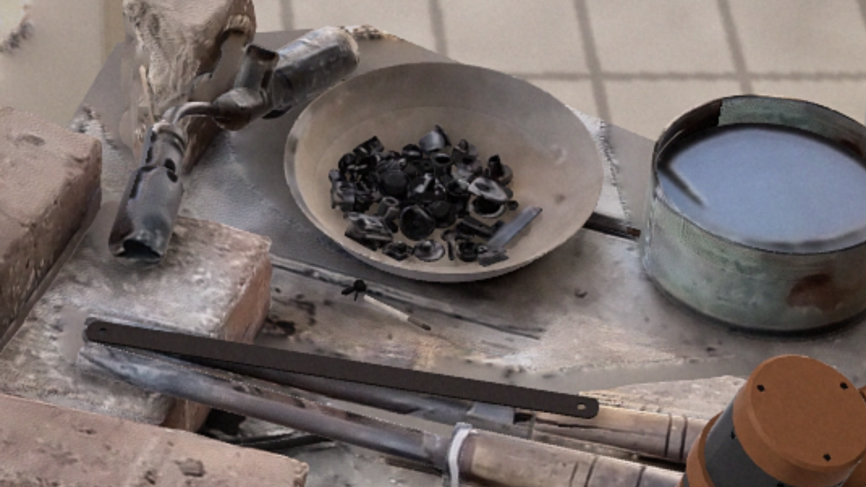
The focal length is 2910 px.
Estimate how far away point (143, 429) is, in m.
1.57
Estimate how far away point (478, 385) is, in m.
1.63
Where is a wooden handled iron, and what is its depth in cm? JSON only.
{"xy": [510, 482], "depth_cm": 159.1}
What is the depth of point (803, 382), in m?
1.37
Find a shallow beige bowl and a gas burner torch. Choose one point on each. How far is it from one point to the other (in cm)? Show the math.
Shallow beige bowl: pixel (546, 178), depth: about 191.6 cm
Gas burner torch: pixel (329, 52), depth: about 194.1 cm
Offset in the image plane: about 16.8 cm
Depth offset = 194.1 - 191.6 = 2.5 cm
Distance = sqrt(offset in the image plane^2 + depth offset^2) = sqrt(16.8^2 + 2.5^2) = 17.0 cm
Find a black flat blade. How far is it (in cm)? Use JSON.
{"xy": [222, 355], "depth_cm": 165.1}
